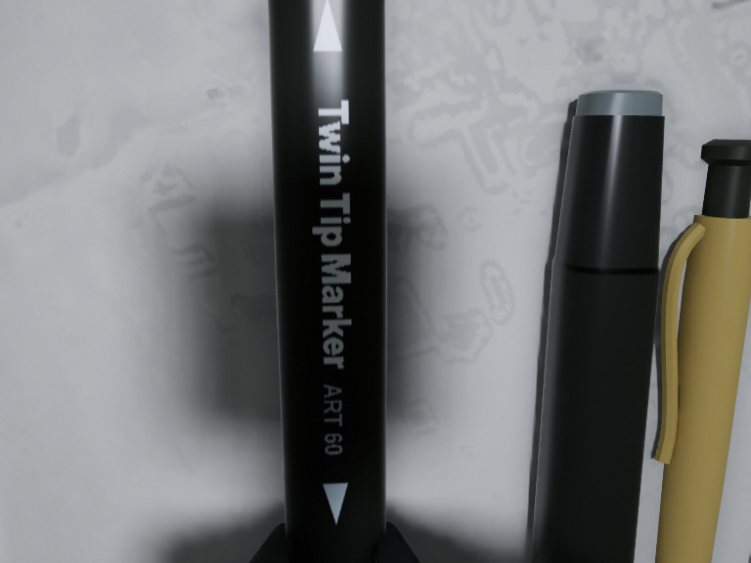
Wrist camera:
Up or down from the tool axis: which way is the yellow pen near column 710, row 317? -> In the gripper frame, the vertical direction toward the yellow pen near column 710, row 317 is up.
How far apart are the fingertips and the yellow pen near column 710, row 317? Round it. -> Distance from the claw tips to the yellow pen near column 710, row 317 is estimated at 0.07 meters.
